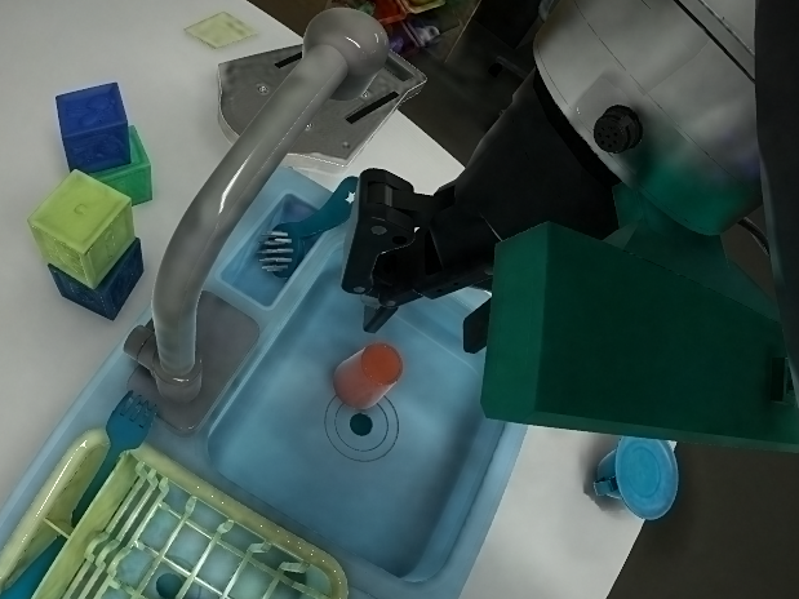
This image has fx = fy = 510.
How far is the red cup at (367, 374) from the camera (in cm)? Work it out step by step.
Real size ~ 3.5 cm
Edges: (351, 357), (385, 392)
Size in pixels = sqrt((385 - 351)**2 + (392 - 357)**2) = 49 px
Distance = focal length * real size / size in pixels = 510 * 3.5 / 49 = 36.4 cm
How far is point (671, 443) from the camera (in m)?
0.518
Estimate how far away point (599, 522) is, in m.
0.455
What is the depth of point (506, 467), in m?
0.337
